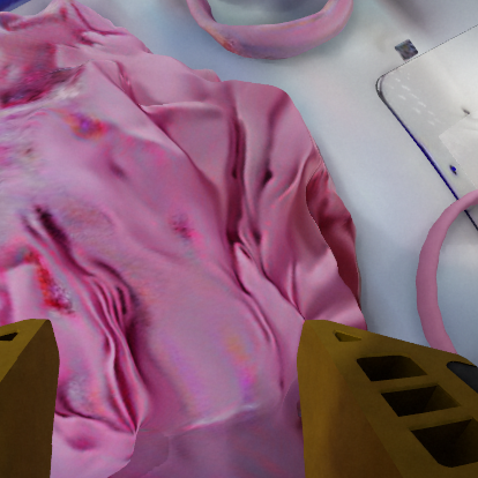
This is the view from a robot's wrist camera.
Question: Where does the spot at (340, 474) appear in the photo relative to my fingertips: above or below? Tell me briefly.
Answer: The spot at (340, 474) appears below the fingertips in the photo.

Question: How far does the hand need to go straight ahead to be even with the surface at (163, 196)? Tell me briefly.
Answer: Around 13.7 cm forward.

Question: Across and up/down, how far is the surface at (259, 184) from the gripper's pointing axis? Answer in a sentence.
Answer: It's 4.1 cm to the right and 3.8 cm down.

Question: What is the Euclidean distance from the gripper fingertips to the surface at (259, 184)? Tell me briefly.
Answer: Close to 16.1 cm.

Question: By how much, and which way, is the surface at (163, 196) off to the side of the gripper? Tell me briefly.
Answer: Best guess: 1.1 cm to the left.

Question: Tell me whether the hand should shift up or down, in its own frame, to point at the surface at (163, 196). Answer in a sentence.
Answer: Move the gripper down.

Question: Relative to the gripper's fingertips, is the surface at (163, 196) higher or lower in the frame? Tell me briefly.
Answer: The surface at (163, 196) is higher in the frame.

